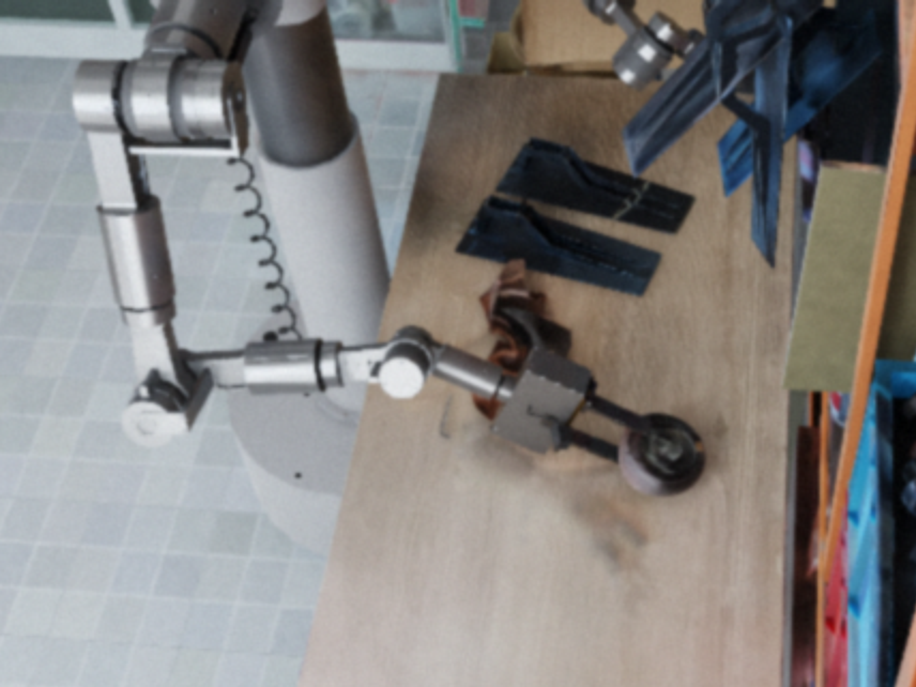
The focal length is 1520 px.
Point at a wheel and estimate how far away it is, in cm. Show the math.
Location: (653, 465)
Opposite edges: (618, 454), (706, 454)
Apparent span = 706 - 618 = 88 px
Physical span ≈ 11.9 cm
Depth = focal length * physical span / apparent span = 1520 * 11.9 / 88 = 205.5 cm
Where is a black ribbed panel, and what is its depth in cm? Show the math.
Location: (525, 176)
Opposite edges: (511, 163), (690, 208)
Apparent span = sqrt((690 - 511)^2 + (208 - 163)^2) = 185 px
Physical span ≈ 29.4 cm
Depth = focal length * physical span / apparent span = 1520 * 29.4 / 185 = 241.6 cm
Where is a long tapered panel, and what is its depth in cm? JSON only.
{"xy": [767, 191], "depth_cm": 176.8}
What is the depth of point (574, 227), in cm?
234.7
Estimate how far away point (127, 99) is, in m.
1.695
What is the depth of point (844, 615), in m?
1.675
